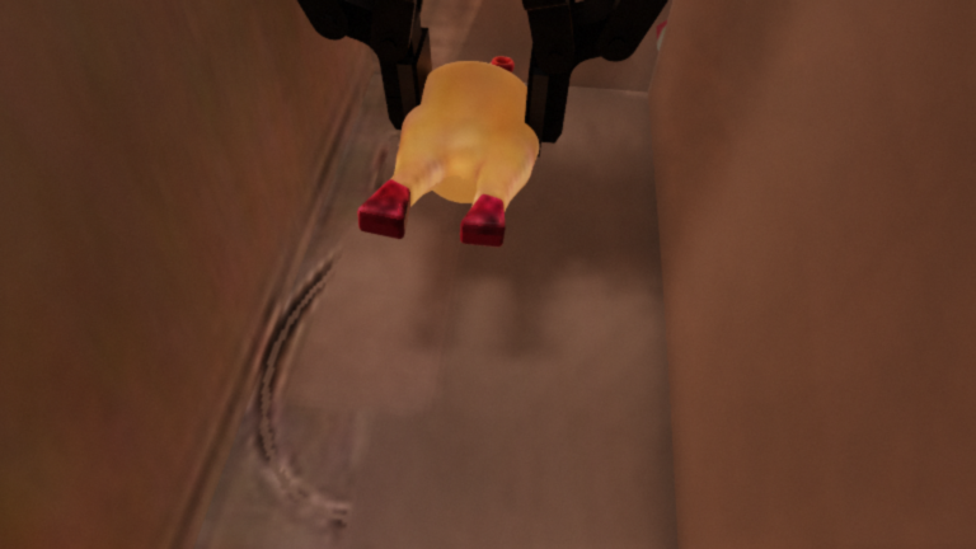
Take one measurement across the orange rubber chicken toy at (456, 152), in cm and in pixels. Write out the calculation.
Actual span ≈ 4.6 cm
Opposite edges: (401, 130), (527, 180)
Span in the image = √((527 - 401)² + (180 - 130)²) = 136 px
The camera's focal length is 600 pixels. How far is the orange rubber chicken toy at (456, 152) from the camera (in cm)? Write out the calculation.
Distance from the camera = focal length · actual span / span in the image = 600 · 4.6 / 136 = 20.3 cm
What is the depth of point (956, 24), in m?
0.082
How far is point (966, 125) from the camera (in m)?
0.079
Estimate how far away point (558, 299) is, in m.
0.243
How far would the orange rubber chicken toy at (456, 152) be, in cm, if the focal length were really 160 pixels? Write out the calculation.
Distance from the camera = focal length · actual span / span in the image = 160 · 4.6 / 136 = 5.4 cm
